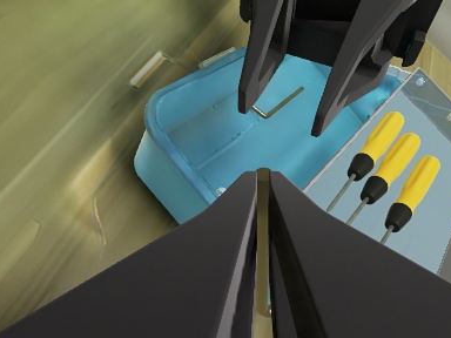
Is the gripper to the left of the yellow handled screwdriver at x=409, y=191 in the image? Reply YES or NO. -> YES
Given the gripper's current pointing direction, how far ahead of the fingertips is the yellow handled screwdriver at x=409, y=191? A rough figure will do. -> 0.16 m
